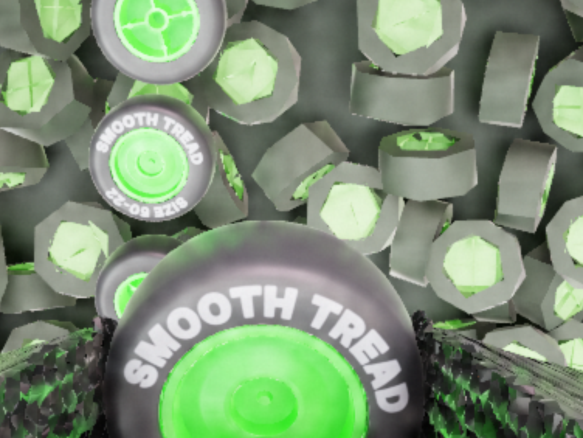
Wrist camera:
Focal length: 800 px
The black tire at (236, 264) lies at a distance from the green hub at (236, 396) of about 24 millimetres.
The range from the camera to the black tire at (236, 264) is 113 millimetres.
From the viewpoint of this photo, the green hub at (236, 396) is 125 millimetres away.
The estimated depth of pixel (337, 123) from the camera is 429 millimetres.
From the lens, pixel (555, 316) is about 411 millimetres away.
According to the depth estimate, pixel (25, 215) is 450 millimetres from the camera.
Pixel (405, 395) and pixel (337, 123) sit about 321 millimetres from each other.
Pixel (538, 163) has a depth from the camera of 395 millimetres.
